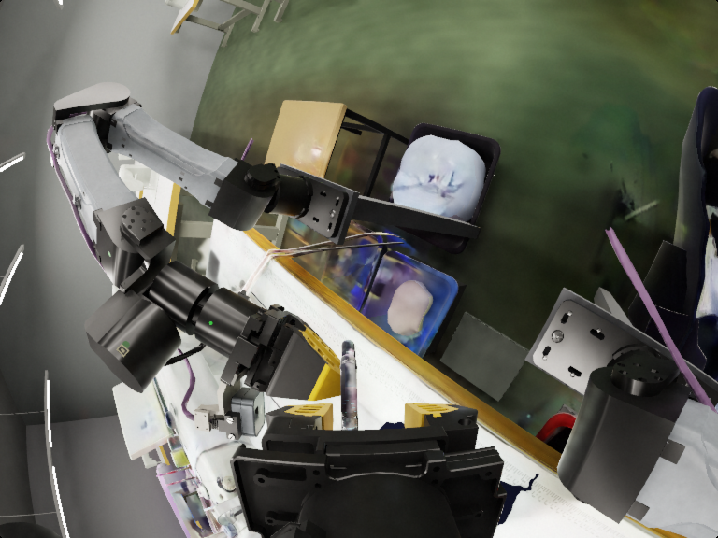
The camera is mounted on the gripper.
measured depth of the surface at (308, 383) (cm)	23.3
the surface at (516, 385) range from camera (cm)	97.6
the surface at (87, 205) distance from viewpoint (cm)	22.0
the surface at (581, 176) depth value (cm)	81.0
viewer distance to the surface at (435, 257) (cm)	121.4
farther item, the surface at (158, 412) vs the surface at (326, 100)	surface at (326, 100)
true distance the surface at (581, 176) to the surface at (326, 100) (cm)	143.5
